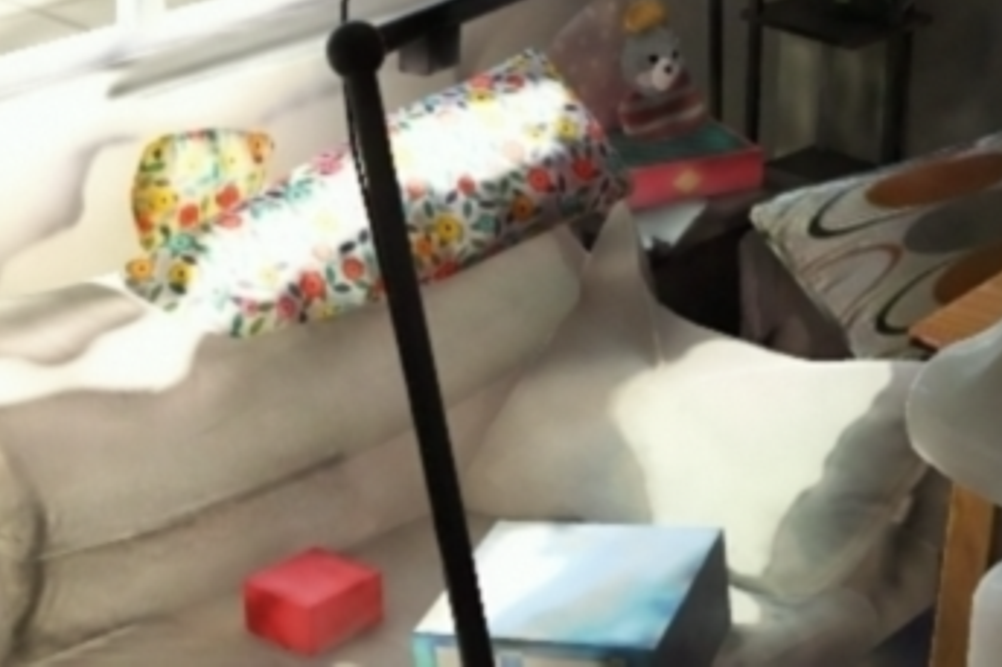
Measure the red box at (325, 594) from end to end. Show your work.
Physical size ≈ 15.5 cm
Opposite edges: (253, 631), (375, 570)
Apparent size = √((375 - 253)² + (631 - 570)²) = 136 px
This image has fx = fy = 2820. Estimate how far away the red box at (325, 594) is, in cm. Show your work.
Depth = focal length · physical size / apparent size = 2820 · 15.5 / 136 = 321.4 cm
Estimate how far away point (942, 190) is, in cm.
374.3
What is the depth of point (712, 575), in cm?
312.0
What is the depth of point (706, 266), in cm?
393.4
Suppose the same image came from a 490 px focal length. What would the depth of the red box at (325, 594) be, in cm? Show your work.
Depth = focal length · physical size / apparent size = 490 · 15.5 / 136 = 55.8 cm
